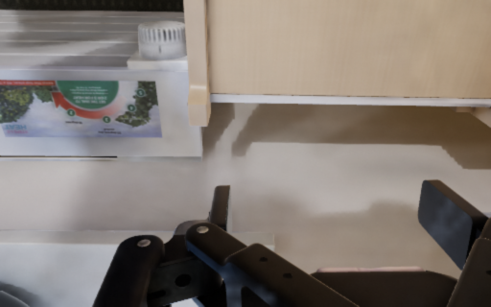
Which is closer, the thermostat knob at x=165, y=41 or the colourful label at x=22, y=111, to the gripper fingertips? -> thermostat knob
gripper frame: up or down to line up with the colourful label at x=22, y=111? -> down
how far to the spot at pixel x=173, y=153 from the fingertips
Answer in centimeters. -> 32.7
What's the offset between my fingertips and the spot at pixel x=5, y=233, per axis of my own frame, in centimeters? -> 27.3 left, 10.9 down, 12.9 forward
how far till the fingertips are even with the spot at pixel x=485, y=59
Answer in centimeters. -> 17.8
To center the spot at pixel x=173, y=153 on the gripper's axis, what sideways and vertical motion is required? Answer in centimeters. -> 14.1 left, 7.8 down
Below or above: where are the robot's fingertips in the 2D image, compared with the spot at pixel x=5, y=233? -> above
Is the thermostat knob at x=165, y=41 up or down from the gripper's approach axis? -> up
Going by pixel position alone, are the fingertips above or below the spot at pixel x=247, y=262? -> above
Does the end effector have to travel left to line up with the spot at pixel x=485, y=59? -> no
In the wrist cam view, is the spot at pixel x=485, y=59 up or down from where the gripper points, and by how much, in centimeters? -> 5.2 up
